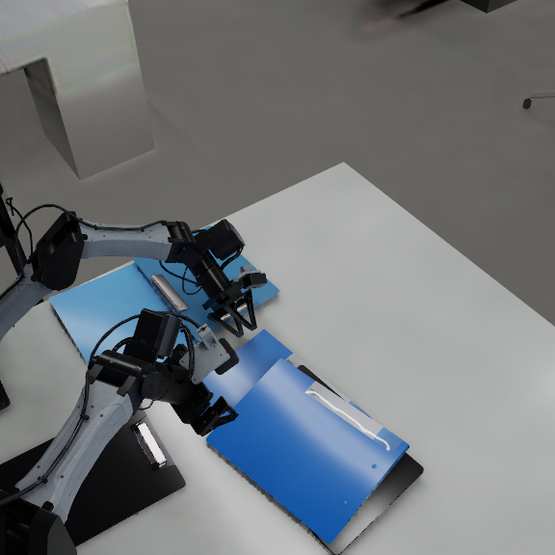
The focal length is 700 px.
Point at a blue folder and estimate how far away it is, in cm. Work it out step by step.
Pixel: (321, 482)
Endpoints: (245, 394), (369, 495)
Size in pixels = sqrt((369 - 245)^2 + (495 - 394)^2) = 160 px
True size: about 30.4 cm
Depth = focal length * true size / size in pixels = 700 * 30.4 / 160 = 133.0 cm
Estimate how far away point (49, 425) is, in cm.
143.2
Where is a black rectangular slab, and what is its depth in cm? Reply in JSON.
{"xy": [390, 486], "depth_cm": 124.8}
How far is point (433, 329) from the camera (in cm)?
150.3
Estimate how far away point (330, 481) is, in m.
1.25
